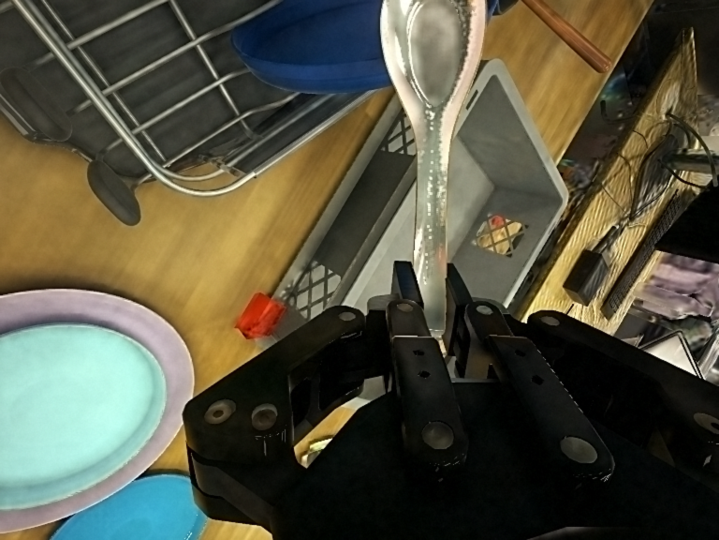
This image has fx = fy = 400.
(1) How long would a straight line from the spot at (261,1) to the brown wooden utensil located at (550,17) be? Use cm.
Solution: about 24.2 cm
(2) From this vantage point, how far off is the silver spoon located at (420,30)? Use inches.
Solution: about 7.0 in
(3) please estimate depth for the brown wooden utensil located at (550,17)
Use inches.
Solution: about 13.4 in
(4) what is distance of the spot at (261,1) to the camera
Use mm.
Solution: about 338 mm
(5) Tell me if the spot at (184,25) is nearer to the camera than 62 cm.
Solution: yes
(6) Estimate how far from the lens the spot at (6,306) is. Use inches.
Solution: about 12.9 in
